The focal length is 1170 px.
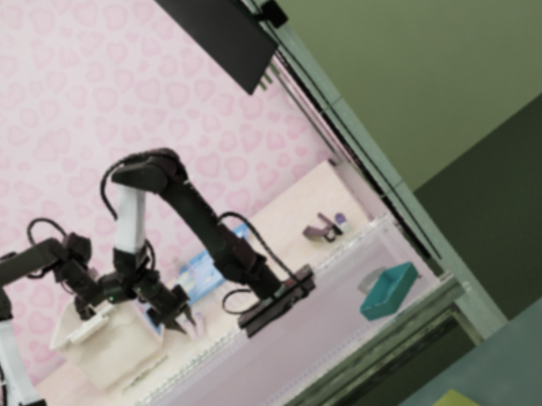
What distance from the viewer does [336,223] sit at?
2717 mm

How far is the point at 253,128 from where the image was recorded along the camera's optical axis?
3.249 m

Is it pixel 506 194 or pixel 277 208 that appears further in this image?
pixel 506 194

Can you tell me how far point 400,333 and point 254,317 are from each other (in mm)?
519

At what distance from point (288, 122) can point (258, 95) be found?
0.113 m

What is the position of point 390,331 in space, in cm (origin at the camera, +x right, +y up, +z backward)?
(21.1, -22.7, -205.3)

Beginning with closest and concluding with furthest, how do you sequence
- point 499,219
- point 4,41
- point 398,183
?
1. point 398,183
2. point 4,41
3. point 499,219

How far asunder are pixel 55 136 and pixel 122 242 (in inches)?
30.03

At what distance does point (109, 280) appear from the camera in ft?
8.650

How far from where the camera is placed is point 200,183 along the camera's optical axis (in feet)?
10.734

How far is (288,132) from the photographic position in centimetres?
326.0

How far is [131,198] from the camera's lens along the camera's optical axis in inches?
98.19

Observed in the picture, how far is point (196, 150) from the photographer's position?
3251 millimetres

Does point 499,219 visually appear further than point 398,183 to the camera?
Yes

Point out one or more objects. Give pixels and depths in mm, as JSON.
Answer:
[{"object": "teal tray", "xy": [387, 288], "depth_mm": 2167}]

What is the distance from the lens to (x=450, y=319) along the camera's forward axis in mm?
3400

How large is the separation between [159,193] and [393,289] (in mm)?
581

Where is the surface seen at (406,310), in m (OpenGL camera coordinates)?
(0.239, -0.189, -2.051)
